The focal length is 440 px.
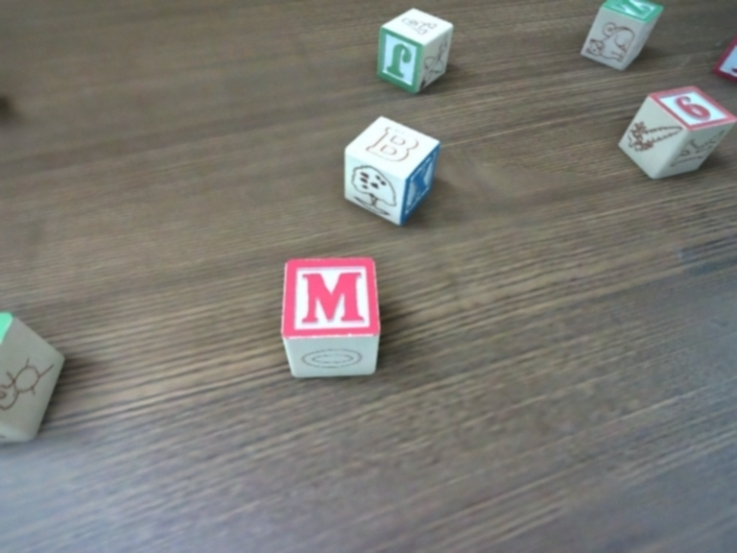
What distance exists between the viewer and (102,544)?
4.92 inches

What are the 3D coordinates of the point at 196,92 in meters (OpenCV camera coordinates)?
(-0.100, -0.106, 0.254)

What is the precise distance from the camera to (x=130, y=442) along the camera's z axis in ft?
0.46

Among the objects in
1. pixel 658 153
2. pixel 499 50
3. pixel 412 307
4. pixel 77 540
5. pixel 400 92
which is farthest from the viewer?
pixel 499 50

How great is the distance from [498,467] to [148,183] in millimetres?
193

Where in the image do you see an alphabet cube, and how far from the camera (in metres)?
(342,334), 0.133 metres

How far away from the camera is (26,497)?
131 mm

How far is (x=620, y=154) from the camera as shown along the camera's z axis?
236 millimetres

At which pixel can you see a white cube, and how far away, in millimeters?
(381, 151), 183 millimeters

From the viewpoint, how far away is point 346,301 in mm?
139

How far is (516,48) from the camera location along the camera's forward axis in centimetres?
29.8

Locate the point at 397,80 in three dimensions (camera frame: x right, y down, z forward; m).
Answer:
(0.018, -0.117, 0.263)

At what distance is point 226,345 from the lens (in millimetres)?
162

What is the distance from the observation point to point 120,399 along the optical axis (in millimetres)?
149

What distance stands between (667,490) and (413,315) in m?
0.10

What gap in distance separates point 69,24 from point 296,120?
187 mm

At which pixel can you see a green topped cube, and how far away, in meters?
(634, 23), 0.265 meters

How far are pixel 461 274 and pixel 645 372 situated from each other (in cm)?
7.7

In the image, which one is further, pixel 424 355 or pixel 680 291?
pixel 680 291

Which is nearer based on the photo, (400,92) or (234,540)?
(234,540)
